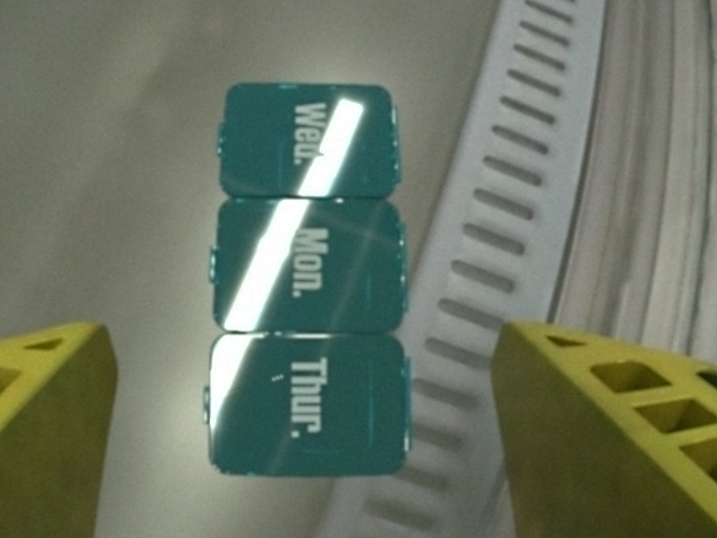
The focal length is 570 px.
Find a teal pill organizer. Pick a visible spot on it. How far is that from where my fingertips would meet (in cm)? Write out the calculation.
Where the fingertips would meet: pixel (305, 351), depth ≈ 9.6 cm
Teal pill organizer: pixel (310, 410), depth ≈ 10.4 cm
Forward = object depth - fingertip depth = 10.4 - 9.6 = 0.8 cm
Right of the fingertips ≈ 0.1 cm
Down from the fingertips ≈ 1.5 cm
Distance = sqrt(forward^2 + right^2 + down^2) = sqrt(0.8^2 + 0.1^2 + 1.5^2) = 1.7 cm
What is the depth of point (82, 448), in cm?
7.7
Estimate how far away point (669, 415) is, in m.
0.062
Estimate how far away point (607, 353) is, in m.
0.076
